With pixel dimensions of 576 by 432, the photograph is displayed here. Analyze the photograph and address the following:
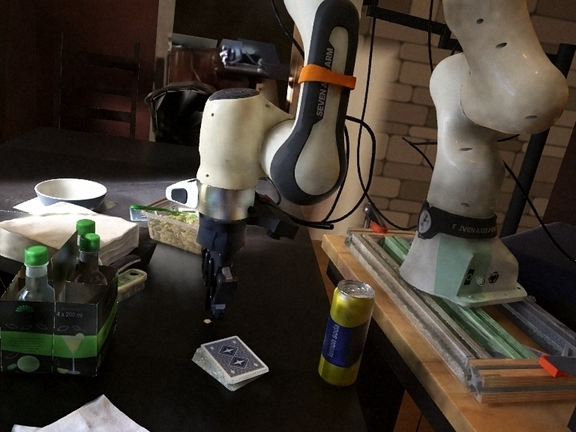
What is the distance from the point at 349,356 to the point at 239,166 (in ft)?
0.992

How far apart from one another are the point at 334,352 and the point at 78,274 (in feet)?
1.190

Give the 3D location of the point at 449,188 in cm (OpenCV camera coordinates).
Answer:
(25.7, -4.4, 80.8)

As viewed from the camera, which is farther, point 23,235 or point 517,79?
point 23,235

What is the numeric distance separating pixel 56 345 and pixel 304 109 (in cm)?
42.8

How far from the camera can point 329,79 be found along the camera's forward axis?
0.619 meters

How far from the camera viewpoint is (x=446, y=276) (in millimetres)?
829

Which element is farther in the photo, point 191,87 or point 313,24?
point 191,87

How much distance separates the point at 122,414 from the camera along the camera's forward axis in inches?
23.83

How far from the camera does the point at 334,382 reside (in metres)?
0.713

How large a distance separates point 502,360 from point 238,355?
370mm

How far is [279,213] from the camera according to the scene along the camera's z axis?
2.554 feet

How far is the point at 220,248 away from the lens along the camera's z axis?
0.744m

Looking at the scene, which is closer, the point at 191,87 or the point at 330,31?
the point at 330,31

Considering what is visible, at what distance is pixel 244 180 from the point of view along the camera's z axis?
2.339 ft

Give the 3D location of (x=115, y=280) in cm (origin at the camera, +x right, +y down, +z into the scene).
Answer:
(-24.0, 8.9, 70.4)

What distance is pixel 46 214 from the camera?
910 millimetres
